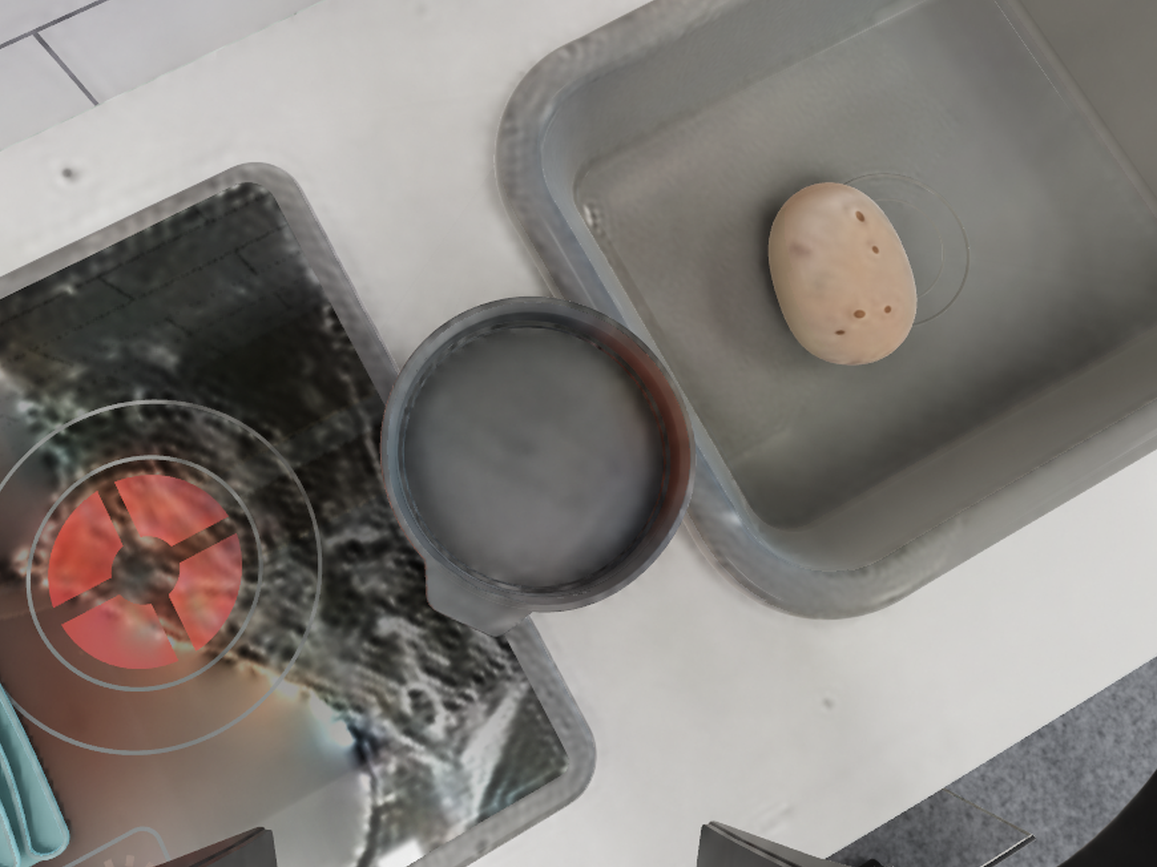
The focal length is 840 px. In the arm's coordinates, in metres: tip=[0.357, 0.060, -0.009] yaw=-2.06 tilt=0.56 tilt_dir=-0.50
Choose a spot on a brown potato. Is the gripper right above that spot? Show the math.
Brown potato: at (867, 310)
Spot straight below the gripper: (484, 748)
Gap right in the picture ≈ 0.119 m
Gap up in the picture ≈ 0.122 m
Picture right, in the arm's axes = (cos(yaw), sin(yaw)) = (cos(-2.06), sin(-2.06)) = (-0.470, -0.883)
Picture up, in the arm's axes = (-sin(yaw), cos(yaw)) = (0.883, -0.470)
Move = gap right · picture right + gap up · picture up = 0.119 · (-0.470, -0.883) + 0.122 · (0.883, -0.470) = (0.052, -0.162) m
Goal = tip + move = (0.357, 0.060) + (0.052, -0.162) = (0.409, -0.102) m
Length of the move = √(0.052² + (-0.162)²) = 0.170 m
Lined up (within 0.02 m)? 0.170 ≥ 0.02, so no
